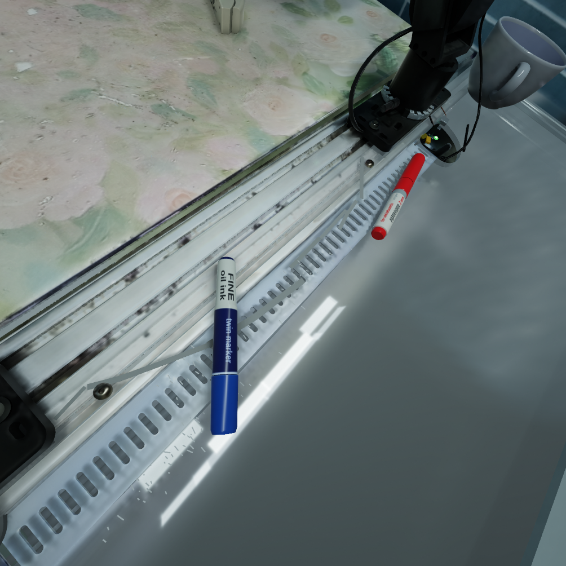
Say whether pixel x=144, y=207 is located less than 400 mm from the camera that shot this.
Yes

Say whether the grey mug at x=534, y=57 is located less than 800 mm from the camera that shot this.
Yes

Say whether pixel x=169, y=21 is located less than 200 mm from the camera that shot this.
No

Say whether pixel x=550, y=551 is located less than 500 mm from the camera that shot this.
Yes

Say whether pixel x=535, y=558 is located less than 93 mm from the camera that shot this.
No

